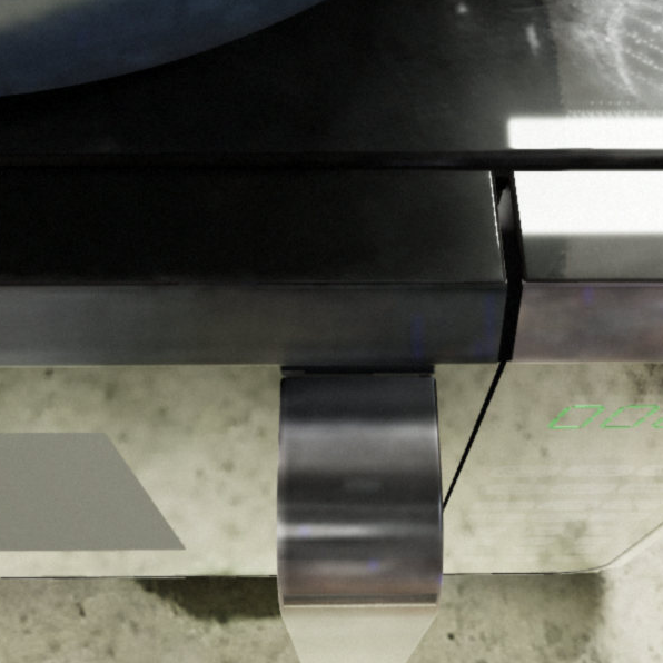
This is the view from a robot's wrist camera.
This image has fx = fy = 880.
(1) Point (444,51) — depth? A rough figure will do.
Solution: 0.17 m or so.
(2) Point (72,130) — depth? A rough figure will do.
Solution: 0.16 m or so.
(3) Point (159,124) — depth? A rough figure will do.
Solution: 0.16 m or so.
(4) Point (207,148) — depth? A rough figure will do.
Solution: 0.16 m or so.
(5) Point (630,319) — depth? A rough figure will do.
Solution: 0.16 m or so.
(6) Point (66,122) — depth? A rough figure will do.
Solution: 0.16 m or so.
